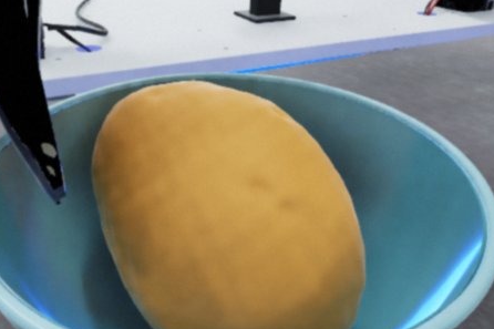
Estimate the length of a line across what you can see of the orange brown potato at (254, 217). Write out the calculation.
Actual span ≈ 5.8 cm
Endpoints: (108, 249), (351, 197)
Span in pixels = √((351 - 108)² + (249 - 197)²) = 249 px
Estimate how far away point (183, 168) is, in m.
0.092
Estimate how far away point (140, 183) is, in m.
0.098
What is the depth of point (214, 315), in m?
0.077
